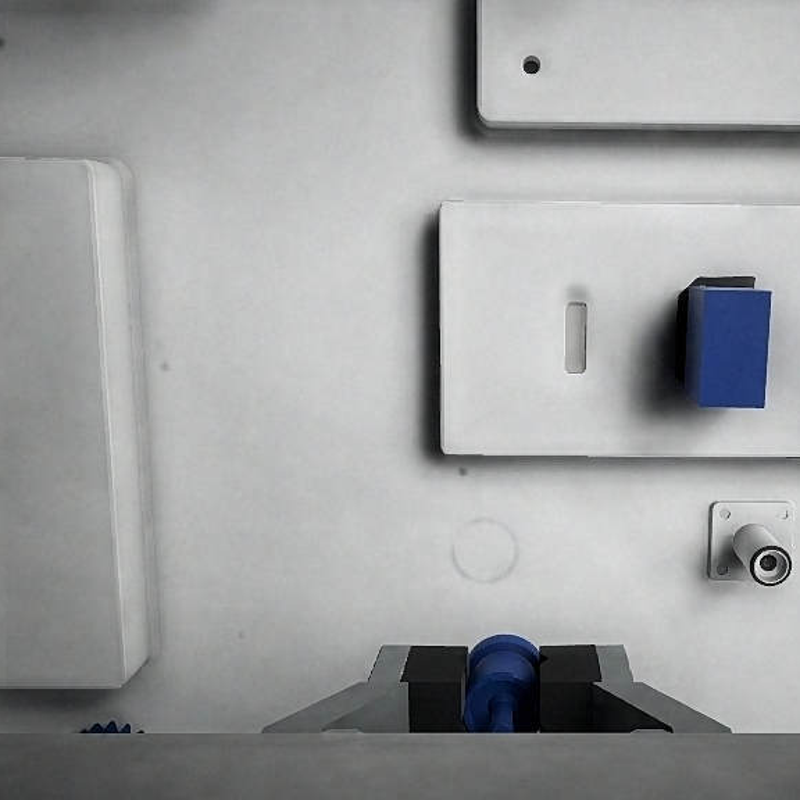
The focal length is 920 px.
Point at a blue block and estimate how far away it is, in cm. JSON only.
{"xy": [721, 335], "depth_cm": 16.5}
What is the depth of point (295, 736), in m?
0.11
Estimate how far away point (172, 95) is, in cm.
18.3
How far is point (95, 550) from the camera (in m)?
0.18
